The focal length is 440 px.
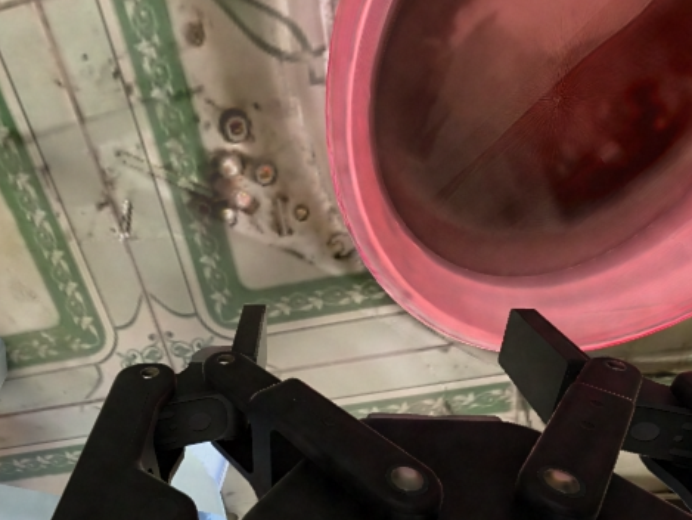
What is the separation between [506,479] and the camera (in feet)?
0.268

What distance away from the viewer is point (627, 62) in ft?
1.000

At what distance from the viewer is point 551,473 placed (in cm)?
7.5

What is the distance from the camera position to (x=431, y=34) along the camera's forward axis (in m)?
0.285

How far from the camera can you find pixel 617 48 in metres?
0.302

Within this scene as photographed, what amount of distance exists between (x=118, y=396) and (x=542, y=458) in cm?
8.7

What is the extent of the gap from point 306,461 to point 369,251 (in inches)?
7.04

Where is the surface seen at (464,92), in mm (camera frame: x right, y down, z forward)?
(62, -91, 297)

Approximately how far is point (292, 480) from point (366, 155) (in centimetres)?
22.1

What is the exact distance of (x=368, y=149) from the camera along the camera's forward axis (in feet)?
0.911

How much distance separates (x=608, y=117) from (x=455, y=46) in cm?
10.4

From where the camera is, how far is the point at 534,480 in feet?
0.241

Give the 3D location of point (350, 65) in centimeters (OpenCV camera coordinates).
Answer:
(-0.4, -8.5, 22.9)

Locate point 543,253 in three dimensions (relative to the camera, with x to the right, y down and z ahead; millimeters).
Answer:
(128, 3, 334)

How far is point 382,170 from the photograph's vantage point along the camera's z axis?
0.303 metres

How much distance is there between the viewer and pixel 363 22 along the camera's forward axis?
23.1 centimetres
